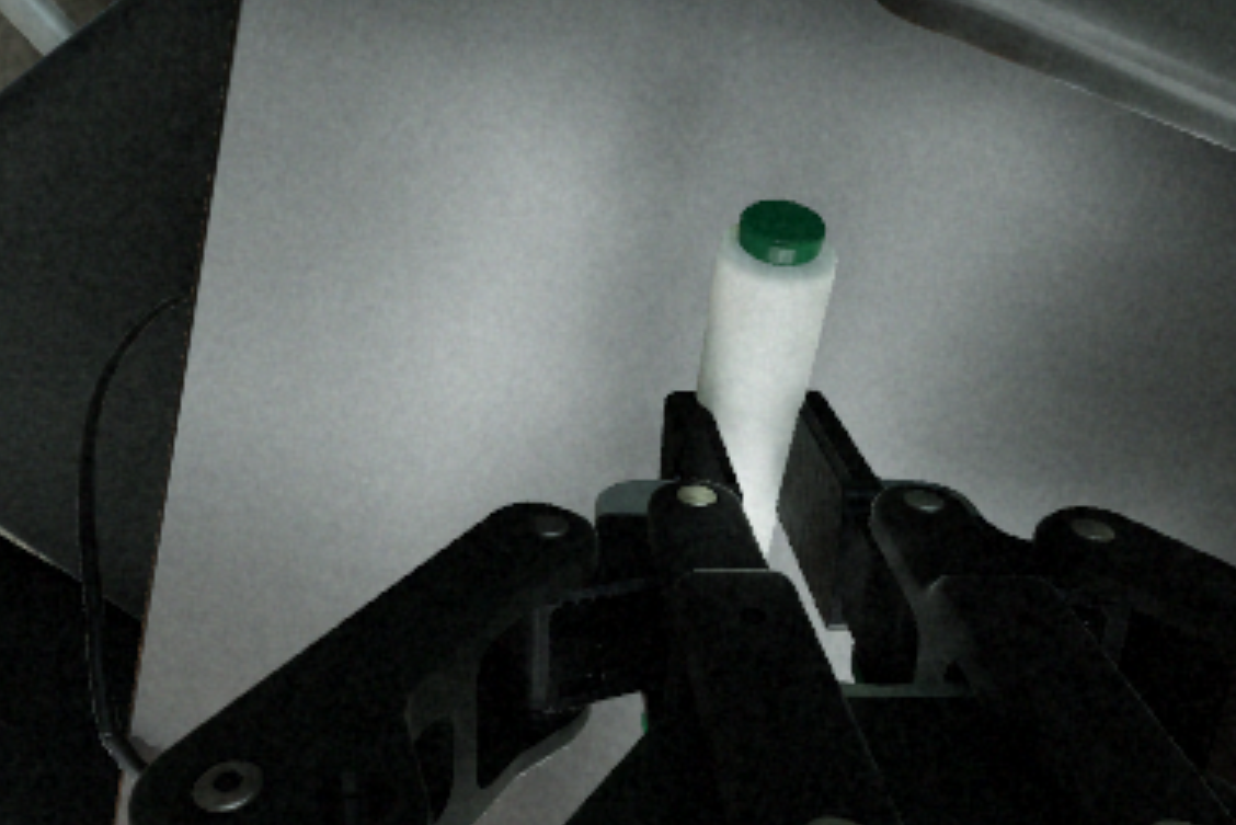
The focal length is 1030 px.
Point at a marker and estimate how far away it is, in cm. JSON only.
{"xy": [770, 340], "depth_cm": 14.7}
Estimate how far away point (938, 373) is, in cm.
23.2
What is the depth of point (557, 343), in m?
0.23
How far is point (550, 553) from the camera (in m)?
0.12
